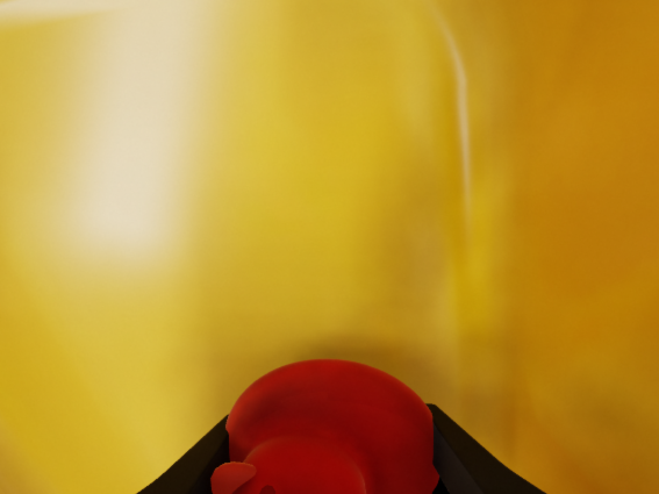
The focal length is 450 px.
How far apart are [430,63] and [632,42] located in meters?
0.036

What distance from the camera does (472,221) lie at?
3.94 inches

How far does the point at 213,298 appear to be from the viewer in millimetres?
101

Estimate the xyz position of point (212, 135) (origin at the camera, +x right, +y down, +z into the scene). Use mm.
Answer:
(-22, -20, 90)

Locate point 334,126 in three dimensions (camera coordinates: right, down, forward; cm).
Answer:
(0.1, -2.2, 9.2)

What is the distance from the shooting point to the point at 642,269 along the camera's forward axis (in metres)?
0.065

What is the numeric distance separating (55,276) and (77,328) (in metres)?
0.013

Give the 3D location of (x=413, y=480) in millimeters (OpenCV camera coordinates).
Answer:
(18, 50, 87)

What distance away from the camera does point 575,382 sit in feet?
0.277

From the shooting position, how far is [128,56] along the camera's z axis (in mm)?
85

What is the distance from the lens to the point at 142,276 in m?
0.098

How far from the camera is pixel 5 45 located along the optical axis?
0.271ft

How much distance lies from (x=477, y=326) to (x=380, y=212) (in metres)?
0.039

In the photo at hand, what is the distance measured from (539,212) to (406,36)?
1.58 inches

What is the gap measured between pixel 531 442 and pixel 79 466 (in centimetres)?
12.0

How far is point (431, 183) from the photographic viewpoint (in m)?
0.098

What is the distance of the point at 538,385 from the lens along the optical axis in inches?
3.85

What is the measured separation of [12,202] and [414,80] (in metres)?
0.080
